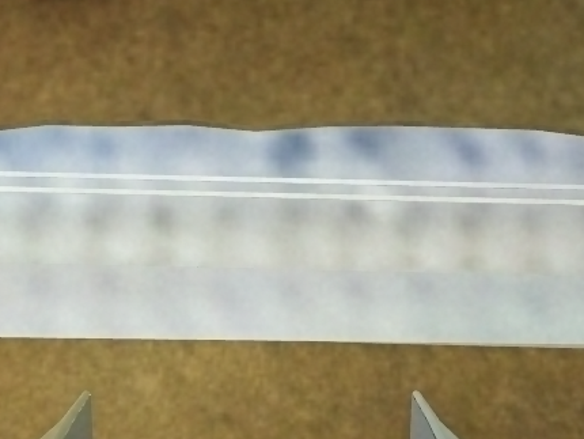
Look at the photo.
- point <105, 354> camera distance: 46.0 cm.
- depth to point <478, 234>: 23.1 cm.
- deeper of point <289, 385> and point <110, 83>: Point <289, 385>.
